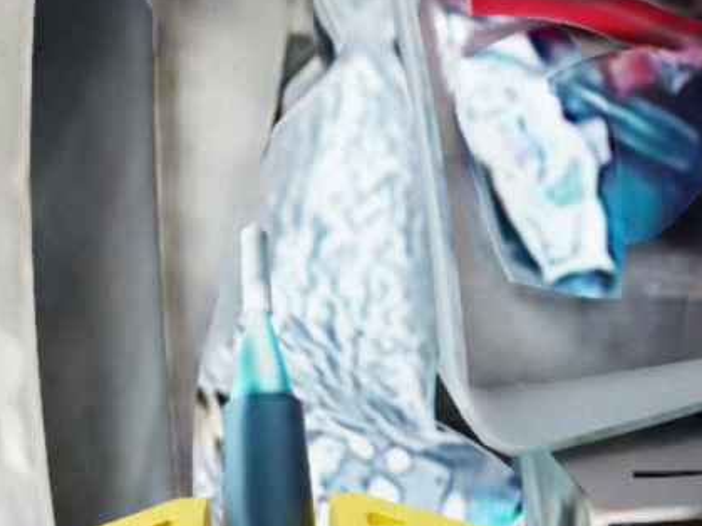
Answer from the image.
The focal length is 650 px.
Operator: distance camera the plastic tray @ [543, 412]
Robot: 19.5 cm
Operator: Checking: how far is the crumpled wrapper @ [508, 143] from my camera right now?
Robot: 20.7 cm
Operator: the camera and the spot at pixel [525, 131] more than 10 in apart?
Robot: no
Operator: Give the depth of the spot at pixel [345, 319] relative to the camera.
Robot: 19.4 cm
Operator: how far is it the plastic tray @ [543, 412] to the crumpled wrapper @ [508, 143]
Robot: 8.7 cm
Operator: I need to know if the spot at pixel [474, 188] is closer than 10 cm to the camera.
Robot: no
